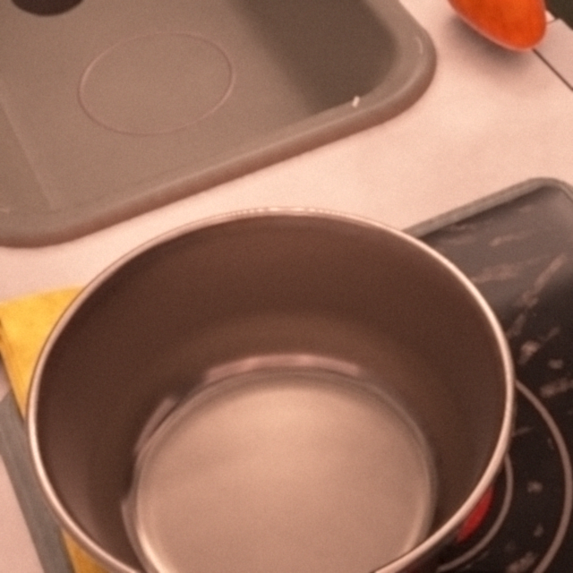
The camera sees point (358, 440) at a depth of 35.1 centimeters.
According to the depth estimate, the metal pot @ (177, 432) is 35.7 centimeters from the camera.
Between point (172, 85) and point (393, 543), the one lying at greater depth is point (172, 85).
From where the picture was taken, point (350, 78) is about 51.0 centimeters away.
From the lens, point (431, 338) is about 34.0 centimeters away.
